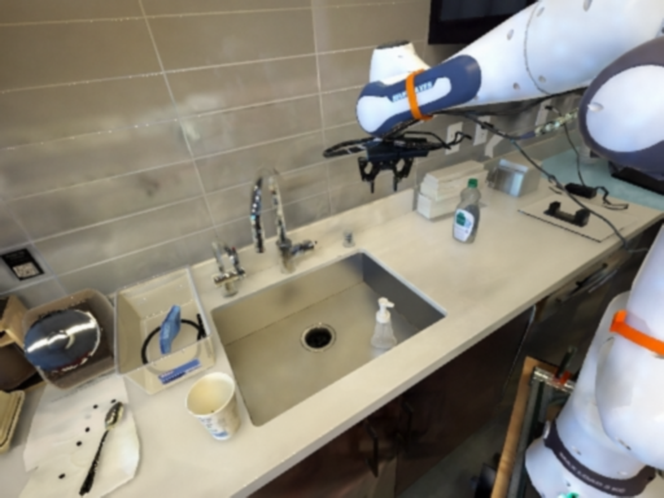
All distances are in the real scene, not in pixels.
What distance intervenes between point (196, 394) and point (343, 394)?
0.976ft

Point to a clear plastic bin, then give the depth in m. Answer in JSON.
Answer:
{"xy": [145, 315], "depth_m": 0.934}

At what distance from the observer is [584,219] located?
111.9 centimetres

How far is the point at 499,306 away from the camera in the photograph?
862 millimetres

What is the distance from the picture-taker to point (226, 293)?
98.1cm

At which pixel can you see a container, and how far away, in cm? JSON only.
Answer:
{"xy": [101, 359], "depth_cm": 72.2}

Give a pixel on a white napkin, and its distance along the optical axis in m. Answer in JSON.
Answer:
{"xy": [121, 464], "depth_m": 0.605}

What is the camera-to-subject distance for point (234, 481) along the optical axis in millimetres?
568

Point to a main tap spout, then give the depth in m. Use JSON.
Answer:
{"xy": [254, 219], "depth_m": 0.738}

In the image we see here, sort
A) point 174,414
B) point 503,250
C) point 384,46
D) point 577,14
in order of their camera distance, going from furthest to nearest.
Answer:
point 503,250 > point 174,414 > point 384,46 > point 577,14

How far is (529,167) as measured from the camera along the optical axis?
130.9cm

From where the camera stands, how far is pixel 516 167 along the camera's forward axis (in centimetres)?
134.4

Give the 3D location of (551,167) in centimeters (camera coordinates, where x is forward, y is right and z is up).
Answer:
(160.8, 111.4, 41.1)

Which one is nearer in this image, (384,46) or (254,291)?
(384,46)

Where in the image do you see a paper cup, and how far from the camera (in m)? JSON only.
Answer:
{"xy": [201, 393], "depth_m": 0.625}

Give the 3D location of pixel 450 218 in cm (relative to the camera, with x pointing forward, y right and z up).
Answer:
(127.3, 47.6, 12.2)

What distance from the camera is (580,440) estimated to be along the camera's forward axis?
477 millimetres

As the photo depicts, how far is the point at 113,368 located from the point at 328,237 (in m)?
0.740

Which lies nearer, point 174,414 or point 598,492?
point 598,492

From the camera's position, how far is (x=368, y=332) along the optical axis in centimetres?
103.8

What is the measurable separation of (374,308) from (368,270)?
141 millimetres

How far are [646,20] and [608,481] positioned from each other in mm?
598
